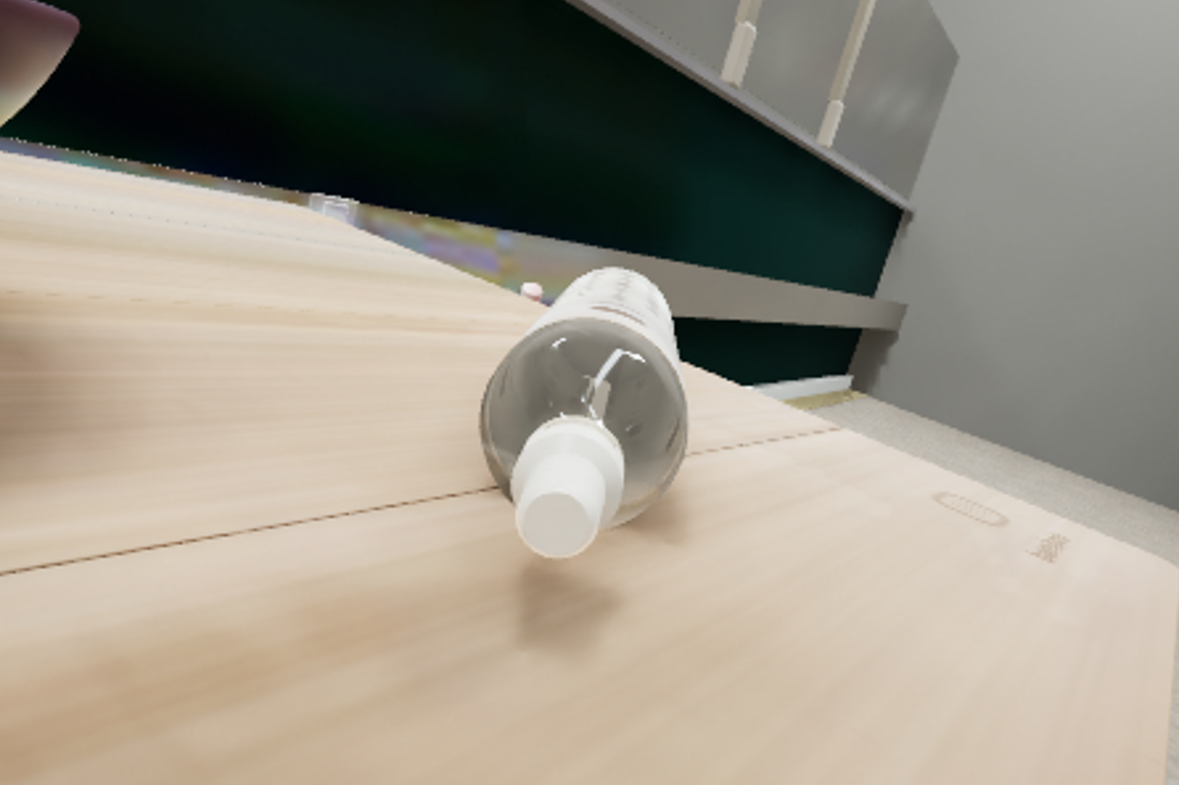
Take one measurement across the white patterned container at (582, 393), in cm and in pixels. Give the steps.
Real size ≈ 4.6 cm
Edge pixels: (523, 338), (673, 478)
Size in the image = sqrt((673 - 523)^2 + (478 - 338)^2) = 205 px
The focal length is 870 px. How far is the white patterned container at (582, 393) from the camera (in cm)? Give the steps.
Depth = focal length * real size / size in the image = 870 * 4.6 / 205 = 19.5 cm
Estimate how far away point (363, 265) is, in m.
0.478
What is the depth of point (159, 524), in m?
0.153
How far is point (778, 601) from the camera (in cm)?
19.9
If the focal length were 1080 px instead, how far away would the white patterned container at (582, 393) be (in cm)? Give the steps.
Depth = focal length * real size / size in the image = 1080 * 4.6 / 205 = 24.2 cm
